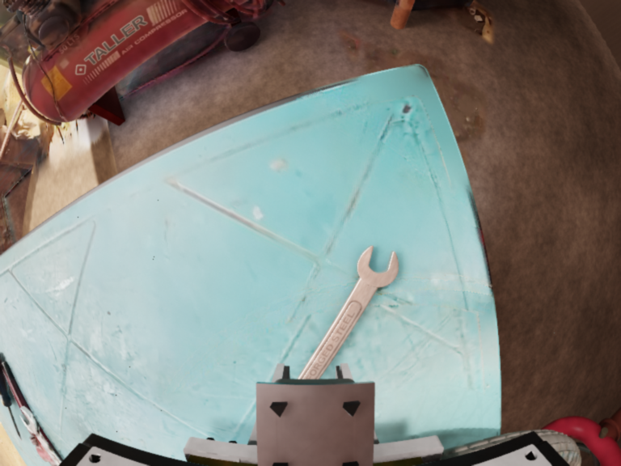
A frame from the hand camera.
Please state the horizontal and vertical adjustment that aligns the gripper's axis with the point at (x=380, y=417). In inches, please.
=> right 2.2 inches, then down 2.9 inches
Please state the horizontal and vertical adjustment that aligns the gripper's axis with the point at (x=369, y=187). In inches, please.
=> right 1.6 inches, then up 4.3 inches
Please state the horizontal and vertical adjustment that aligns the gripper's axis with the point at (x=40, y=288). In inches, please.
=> left 11.3 inches, then up 0.7 inches
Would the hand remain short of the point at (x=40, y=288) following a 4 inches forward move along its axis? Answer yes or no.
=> no
